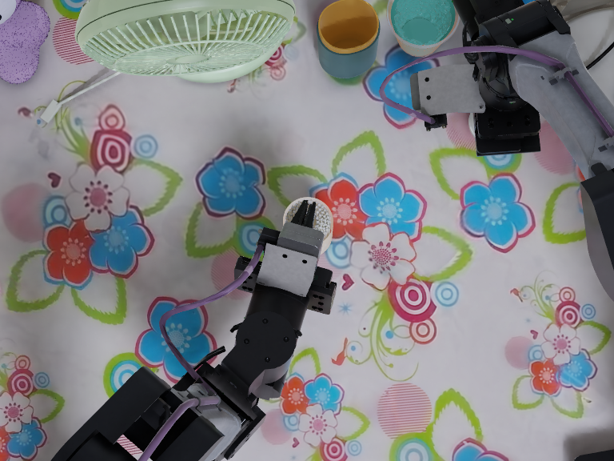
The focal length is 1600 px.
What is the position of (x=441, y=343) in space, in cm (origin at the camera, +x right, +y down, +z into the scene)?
(14.8, 12.4, 176.2)

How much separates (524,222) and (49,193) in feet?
1.749

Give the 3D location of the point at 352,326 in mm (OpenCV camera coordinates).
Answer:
(51, 106, 1766)

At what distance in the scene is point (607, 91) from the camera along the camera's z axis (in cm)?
254.3

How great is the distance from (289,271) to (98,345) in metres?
0.303

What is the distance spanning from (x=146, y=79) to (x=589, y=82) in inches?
22.91

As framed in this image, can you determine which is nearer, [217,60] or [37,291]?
[217,60]

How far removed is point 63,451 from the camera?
1.309 meters

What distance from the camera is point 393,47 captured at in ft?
6.023

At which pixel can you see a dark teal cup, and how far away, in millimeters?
(346, 58), 1743 millimeters

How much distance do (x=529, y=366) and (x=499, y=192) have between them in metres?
0.198

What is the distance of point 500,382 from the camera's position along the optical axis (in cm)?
175.1

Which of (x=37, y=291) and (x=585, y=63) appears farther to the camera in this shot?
(x=585, y=63)

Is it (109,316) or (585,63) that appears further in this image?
(585,63)

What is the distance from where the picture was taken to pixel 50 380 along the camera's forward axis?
1.756m

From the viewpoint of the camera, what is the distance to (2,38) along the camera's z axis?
1.774 metres

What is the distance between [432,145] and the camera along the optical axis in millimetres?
1810

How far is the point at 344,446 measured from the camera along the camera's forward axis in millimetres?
1738
